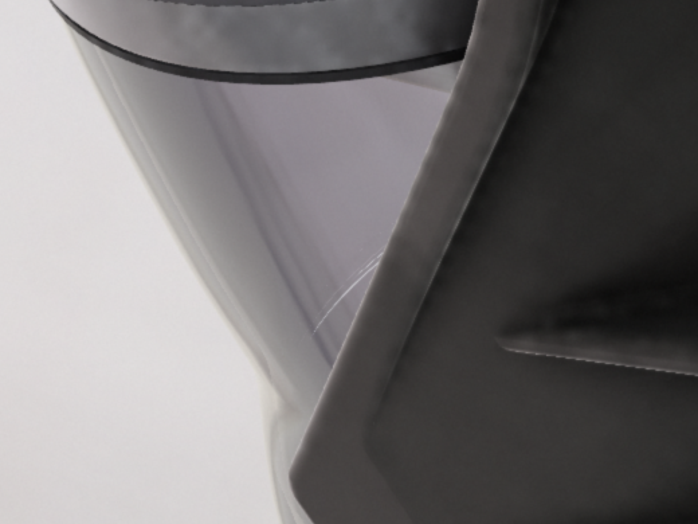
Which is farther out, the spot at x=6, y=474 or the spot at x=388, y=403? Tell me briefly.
Looks like the spot at x=6, y=474.
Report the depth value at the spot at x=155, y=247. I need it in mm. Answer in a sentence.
The depth is 429 millimetres.
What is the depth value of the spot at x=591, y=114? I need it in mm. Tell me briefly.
Looks like 201 millimetres.
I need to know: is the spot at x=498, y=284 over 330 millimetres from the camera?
no
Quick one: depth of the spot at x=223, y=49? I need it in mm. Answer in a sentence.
It's roughly 215 millimetres from the lens.
